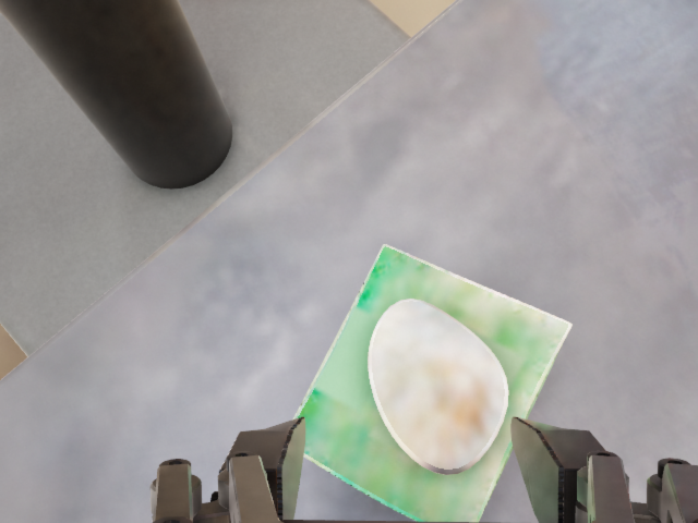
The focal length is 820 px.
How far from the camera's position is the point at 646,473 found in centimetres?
34.9

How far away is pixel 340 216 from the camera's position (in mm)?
388

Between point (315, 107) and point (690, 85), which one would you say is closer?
point (690, 85)

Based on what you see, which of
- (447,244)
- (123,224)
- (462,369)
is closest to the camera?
(462,369)

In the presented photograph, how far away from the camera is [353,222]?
15.21 inches

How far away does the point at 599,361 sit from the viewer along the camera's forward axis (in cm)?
36.2

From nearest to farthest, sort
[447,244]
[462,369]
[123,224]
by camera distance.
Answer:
[462,369] < [447,244] < [123,224]

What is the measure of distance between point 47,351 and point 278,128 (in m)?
0.596

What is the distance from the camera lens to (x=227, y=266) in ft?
1.259

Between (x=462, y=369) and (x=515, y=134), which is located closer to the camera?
(x=462, y=369)

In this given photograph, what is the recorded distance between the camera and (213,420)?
36.5 centimetres

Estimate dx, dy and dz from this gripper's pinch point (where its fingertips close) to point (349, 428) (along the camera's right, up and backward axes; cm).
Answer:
(-1.6, -1.1, -5.1)

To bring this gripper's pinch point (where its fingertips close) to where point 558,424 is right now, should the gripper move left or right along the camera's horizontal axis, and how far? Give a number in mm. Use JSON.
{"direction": "right", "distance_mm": 74}

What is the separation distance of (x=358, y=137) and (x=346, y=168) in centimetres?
1.7

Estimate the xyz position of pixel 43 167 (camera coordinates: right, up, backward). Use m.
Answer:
(-0.350, 0.108, -0.941)

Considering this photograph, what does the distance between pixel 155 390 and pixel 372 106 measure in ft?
0.555

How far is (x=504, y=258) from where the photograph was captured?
0.378 m

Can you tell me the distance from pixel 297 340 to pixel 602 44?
20.8 centimetres

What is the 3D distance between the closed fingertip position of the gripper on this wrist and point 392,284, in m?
0.076

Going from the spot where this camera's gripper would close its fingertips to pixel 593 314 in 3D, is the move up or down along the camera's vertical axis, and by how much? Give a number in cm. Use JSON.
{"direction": "up", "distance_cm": 2.3}

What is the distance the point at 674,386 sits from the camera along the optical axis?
14.09 inches

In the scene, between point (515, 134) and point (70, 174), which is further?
point (70, 174)

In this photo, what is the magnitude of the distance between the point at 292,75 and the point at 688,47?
0.610 metres

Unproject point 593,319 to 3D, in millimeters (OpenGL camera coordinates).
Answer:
(109, -26, -368)

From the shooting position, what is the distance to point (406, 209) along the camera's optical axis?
387 millimetres

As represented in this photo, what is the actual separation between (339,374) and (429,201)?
12.6 centimetres

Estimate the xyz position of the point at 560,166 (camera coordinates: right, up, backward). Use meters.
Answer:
(0.100, 0.045, -0.388)
